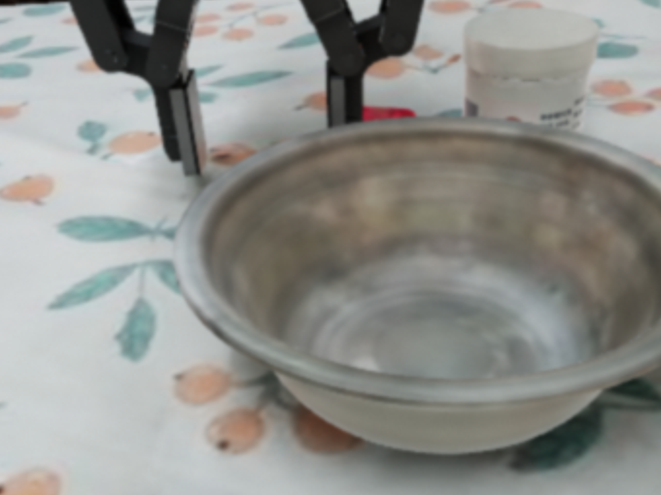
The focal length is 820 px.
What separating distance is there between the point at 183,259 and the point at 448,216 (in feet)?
0.327

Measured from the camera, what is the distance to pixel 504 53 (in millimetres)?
306

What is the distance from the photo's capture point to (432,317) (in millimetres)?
247

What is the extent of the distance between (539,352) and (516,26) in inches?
5.80

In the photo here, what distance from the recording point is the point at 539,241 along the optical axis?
25.2 cm

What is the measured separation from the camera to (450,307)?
0.828ft

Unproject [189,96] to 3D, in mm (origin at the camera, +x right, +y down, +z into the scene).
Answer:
(-53, -57, 306)

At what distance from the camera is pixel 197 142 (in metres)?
0.316

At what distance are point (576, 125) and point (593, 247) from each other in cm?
10.4

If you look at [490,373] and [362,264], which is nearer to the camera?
[490,373]

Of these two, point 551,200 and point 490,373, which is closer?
point 490,373

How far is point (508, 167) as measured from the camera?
0.842 ft

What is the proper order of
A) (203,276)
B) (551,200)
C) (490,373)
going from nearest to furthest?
1. (203,276)
2. (490,373)
3. (551,200)

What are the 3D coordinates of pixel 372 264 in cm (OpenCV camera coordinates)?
(1.3, 0.6, 26.4)

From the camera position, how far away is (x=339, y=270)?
0.260m

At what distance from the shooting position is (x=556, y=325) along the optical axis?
9.43 inches

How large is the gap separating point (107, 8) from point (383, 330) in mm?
149
